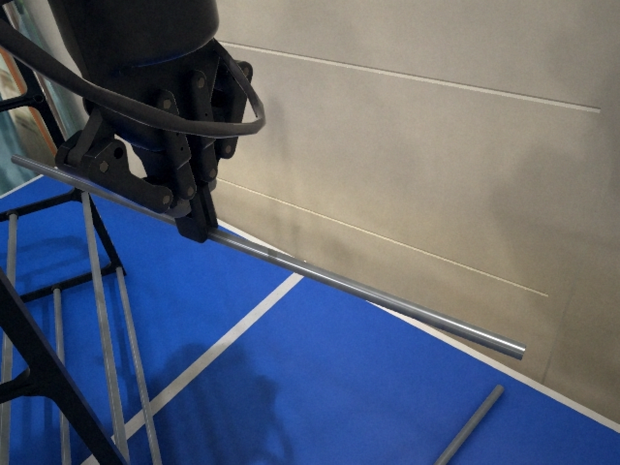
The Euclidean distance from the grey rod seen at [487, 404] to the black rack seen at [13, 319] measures 0.46 m.
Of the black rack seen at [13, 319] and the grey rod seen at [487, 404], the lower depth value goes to the black rack.
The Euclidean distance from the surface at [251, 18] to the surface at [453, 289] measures 0.48 m.
